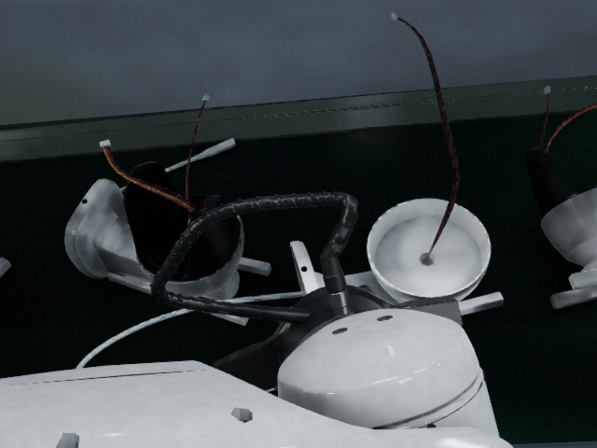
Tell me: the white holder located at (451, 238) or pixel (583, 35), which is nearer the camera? the white holder located at (451, 238)
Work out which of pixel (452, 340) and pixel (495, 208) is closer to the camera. pixel (452, 340)
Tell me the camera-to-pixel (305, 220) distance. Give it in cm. 67.7 cm
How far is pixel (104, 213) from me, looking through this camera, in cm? 62.8 cm
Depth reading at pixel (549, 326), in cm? 58.9 cm
